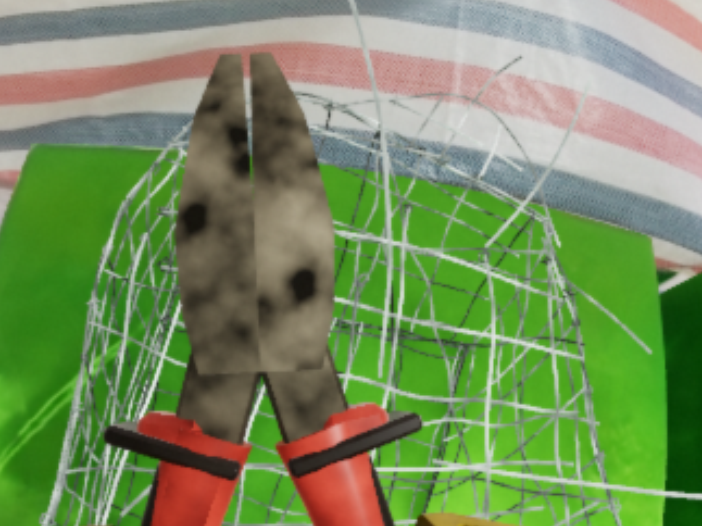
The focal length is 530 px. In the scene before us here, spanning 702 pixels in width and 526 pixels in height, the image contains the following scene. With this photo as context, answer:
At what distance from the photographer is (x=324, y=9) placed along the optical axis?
66.2cm

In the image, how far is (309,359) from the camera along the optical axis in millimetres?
84

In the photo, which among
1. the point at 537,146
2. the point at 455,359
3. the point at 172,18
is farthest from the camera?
the point at 537,146

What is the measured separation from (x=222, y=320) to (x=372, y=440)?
31mm

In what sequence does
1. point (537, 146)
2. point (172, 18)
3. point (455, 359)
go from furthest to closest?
point (537, 146) → point (172, 18) → point (455, 359)

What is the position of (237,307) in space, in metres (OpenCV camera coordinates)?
(-0.018, 0.007, 0.084)

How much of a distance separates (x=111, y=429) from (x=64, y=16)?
675 mm

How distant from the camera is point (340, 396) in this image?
0.278 feet

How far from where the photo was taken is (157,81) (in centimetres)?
69.9

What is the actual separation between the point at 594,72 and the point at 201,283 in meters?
0.784

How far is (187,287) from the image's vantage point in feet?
0.275

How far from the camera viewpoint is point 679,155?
2.424 feet

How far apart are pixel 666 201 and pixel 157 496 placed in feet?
2.858

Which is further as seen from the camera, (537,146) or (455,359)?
(537,146)

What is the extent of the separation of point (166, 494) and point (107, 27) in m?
0.681

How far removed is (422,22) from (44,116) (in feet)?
1.862

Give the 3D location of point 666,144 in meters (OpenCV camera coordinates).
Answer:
(0.500, -0.202, 0.737)

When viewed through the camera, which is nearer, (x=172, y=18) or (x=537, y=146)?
(x=172, y=18)

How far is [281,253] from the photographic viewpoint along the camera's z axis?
0.088m

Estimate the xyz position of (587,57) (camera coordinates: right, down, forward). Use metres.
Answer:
(0.352, -0.306, 0.697)

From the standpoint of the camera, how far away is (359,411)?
0.084m

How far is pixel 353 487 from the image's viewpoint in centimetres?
7.9
